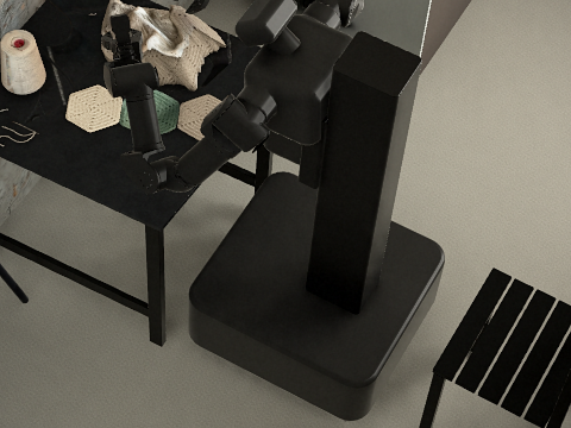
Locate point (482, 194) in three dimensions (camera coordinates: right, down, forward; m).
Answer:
(0.659, -0.066, 5.223)

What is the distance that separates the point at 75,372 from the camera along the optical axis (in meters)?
4.760

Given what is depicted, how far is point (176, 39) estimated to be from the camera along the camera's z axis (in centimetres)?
450.7

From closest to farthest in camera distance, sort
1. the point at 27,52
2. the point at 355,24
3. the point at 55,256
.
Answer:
the point at 27,52 < the point at 55,256 < the point at 355,24

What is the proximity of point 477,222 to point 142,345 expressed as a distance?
3.909 feet

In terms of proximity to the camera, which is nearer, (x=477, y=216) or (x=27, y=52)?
(x=27, y=52)

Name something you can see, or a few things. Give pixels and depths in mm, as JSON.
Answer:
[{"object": "cream cord spool", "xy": [14, 57], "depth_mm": 4288}, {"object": "cream crocheted motif", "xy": [95, 104], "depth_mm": 4411}, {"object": "chair", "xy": [483, 348], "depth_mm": 4369}]

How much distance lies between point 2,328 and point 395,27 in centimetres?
167.0

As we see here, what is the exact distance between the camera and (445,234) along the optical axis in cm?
512.2

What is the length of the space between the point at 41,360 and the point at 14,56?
3.330 ft

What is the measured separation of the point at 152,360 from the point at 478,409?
101.1 centimetres

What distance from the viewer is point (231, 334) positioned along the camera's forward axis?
4572mm

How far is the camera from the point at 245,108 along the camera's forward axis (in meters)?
3.834

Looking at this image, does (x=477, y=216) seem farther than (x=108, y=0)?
Yes

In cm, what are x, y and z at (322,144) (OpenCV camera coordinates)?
(9.6, -17.9, 399.7)

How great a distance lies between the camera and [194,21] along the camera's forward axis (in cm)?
451.5

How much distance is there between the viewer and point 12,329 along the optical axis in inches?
190.29

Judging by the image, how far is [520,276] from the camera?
5.045 metres
